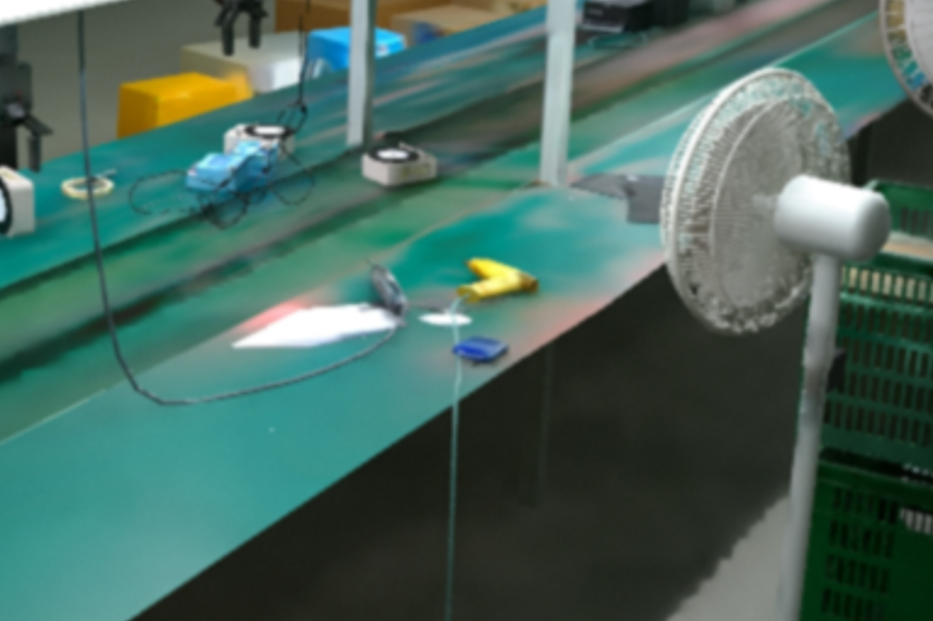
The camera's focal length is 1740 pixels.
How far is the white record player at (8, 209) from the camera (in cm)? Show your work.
Real span ≈ 12.2 cm
Endpoints: (8, 168), (8, 235)
Span in pixels = 235 - 168 = 67 px
Depth = focal length * real span / span in pixels = 1740 * 12.2 / 67 = 316.8 cm
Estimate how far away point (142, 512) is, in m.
2.054
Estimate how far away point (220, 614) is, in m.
3.209
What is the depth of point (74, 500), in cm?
208.0
